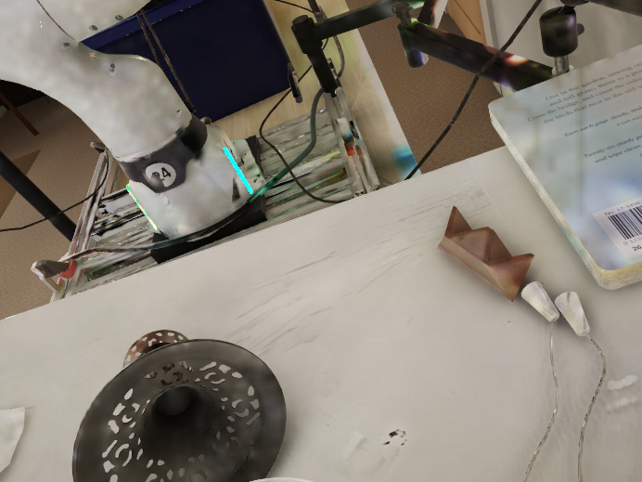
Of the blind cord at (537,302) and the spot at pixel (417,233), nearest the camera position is the blind cord at (537,302).
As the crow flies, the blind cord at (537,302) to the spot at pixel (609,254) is 0.044 metres.
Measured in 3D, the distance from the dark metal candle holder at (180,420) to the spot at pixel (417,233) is 0.178 metres.
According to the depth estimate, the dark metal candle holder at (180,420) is 0.289 metres from the camera.
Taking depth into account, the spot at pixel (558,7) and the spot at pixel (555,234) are 0.197 metres apart.
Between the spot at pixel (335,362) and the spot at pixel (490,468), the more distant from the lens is the spot at pixel (335,362).
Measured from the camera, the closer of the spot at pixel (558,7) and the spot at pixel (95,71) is the spot at pixel (558,7).
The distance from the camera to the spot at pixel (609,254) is 0.263 metres.
